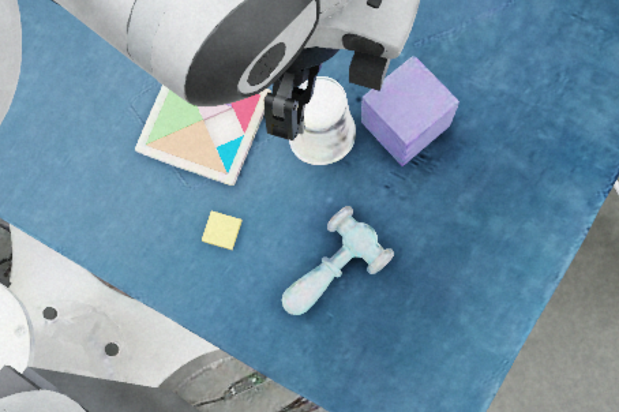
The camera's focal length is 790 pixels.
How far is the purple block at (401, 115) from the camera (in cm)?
88.3
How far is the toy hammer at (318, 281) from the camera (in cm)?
83.0
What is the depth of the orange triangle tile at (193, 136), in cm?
94.4
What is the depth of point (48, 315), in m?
1.493
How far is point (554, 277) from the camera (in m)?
0.848
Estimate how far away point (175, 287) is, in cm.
86.2
